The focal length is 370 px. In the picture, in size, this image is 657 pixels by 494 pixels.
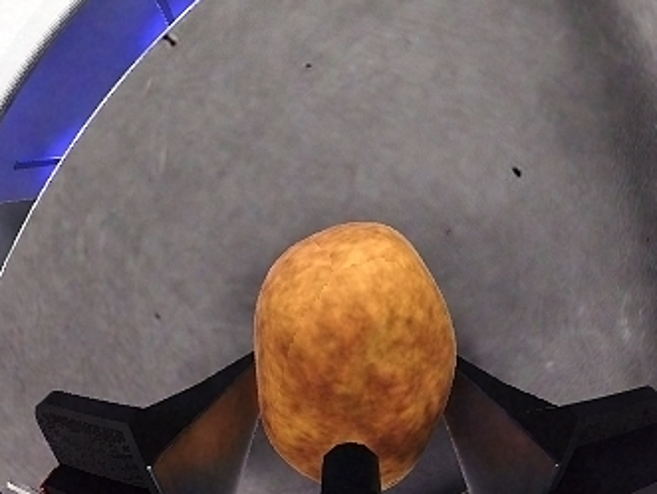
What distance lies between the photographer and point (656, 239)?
161 mm

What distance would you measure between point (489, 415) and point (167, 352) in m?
0.128

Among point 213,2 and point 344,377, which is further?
point 213,2

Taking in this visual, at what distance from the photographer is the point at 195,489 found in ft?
0.229

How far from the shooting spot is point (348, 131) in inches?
5.38

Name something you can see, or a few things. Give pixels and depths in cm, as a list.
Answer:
- brown potato [368, 290]: 8.5 cm

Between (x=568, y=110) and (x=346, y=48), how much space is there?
0.359 ft

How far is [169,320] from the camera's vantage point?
143mm

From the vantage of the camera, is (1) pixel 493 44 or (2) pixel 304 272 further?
(1) pixel 493 44

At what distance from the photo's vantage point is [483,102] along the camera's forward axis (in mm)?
139

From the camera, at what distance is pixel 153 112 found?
128 mm

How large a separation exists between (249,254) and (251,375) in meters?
0.050

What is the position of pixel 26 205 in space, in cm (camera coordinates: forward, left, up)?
(80.8, 86.7, 12.0)

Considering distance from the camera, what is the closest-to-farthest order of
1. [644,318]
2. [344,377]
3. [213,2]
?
[344,377], [213,2], [644,318]

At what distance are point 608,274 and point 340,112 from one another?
0.164 metres

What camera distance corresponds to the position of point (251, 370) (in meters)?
0.109

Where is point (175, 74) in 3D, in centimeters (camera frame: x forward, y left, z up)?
(12.6, 6.1, 6.8)

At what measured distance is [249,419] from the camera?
10.6cm
